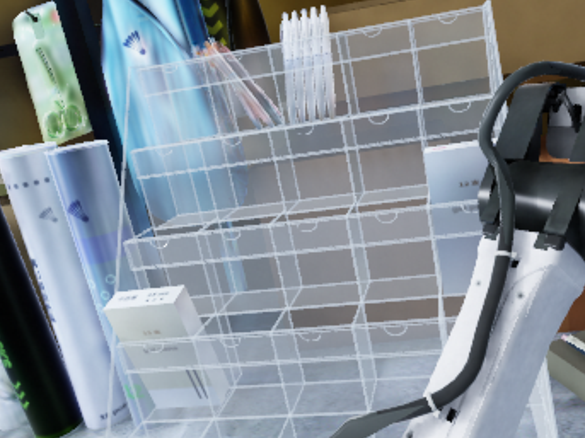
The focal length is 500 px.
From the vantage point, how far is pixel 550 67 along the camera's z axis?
314 mm

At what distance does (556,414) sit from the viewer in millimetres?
562

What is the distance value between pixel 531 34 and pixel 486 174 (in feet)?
1.148

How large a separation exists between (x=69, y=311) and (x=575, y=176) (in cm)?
65.0

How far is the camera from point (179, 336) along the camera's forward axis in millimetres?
546

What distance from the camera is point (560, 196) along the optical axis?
0.995ft

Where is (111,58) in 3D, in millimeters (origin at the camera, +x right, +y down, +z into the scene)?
(-242, -223, 728)

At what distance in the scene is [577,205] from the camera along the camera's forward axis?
292 mm

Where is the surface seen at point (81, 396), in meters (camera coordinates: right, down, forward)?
(-0.283, 0.242, 0.765)

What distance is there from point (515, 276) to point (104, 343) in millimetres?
615

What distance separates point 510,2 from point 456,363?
0.494 meters

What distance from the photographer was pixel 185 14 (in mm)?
689

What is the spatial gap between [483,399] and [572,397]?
38.7cm

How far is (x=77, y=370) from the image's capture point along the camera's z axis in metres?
0.751

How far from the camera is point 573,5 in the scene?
574 mm

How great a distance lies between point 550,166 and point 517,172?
2.3 cm

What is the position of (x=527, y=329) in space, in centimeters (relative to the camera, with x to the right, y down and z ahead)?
(14.7, 6.9, 29.8)

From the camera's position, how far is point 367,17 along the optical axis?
0.638 m
